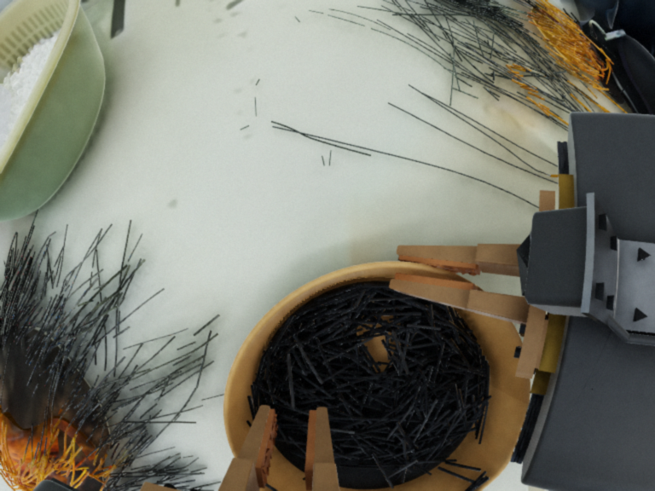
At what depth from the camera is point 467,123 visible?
0.179m

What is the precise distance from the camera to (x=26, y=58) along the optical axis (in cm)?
16.2

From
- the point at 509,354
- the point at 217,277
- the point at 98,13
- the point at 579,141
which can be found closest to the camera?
the point at 579,141

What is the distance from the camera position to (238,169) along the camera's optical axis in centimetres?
18.2

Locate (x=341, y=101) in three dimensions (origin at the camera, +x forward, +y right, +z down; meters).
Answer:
(0.185, 0.009, -0.089)

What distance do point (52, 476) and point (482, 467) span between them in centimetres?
32.6

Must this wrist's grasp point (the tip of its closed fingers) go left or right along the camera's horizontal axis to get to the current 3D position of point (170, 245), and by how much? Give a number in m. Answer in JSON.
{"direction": "left", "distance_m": 0.081}

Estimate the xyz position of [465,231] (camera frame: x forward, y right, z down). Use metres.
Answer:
(0.177, 0.081, -0.008)

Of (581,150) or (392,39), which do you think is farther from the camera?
(392,39)

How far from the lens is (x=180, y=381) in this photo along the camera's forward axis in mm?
171

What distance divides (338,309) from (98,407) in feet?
0.613

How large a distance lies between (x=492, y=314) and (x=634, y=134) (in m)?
0.088

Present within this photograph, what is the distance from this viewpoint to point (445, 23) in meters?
0.192

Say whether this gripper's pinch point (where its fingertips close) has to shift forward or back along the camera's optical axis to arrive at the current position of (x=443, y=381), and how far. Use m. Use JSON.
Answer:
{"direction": "forward", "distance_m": 0.040}

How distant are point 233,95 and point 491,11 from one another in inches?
8.25

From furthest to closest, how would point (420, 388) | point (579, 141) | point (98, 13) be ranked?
point (98, 13), point (420, 388), point (579, 141)

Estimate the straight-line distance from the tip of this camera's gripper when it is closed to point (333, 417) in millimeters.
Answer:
41

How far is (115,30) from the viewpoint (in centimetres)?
19.9

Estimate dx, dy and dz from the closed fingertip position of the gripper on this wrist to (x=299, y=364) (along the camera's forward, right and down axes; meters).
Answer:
(0.032, 0.000, -0.014)

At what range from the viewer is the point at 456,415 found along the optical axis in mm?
147

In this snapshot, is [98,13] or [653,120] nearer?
[653,120]

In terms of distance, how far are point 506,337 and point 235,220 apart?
0.157 meters

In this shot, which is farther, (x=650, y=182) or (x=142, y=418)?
(x=142, y=418)

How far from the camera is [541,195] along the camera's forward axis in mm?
95

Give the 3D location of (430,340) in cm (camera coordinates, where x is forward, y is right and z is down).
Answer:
(16.5, 5.7, 5.2)

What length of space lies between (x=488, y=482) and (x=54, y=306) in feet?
0.968

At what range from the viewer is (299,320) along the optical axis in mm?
157
